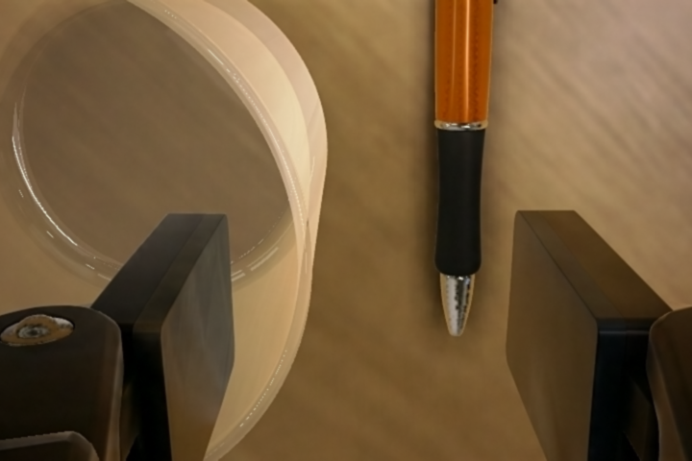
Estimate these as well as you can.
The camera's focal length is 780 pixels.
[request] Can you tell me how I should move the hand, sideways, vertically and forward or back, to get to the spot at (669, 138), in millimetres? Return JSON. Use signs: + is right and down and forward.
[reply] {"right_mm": 75, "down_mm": -4, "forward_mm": 91}
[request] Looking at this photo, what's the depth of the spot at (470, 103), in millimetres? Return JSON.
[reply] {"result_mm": 176}
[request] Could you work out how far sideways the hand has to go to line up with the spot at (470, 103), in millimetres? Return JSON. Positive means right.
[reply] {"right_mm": 24}
